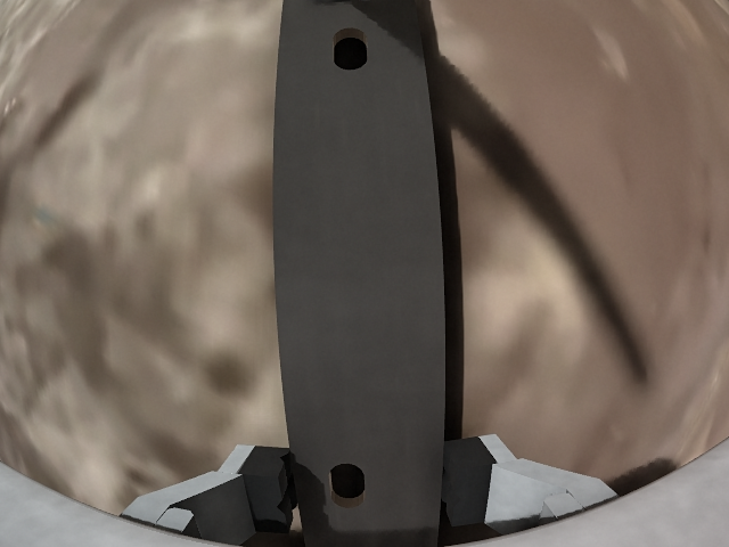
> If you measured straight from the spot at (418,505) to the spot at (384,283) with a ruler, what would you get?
about 61 millimeters
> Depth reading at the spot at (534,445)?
about 92 millimeters
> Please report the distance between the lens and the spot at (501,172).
about 91 millimeters
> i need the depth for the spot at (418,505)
about 76 millimeters
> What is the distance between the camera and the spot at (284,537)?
about 91 millimeters
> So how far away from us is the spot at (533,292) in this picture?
about 91 millimeters
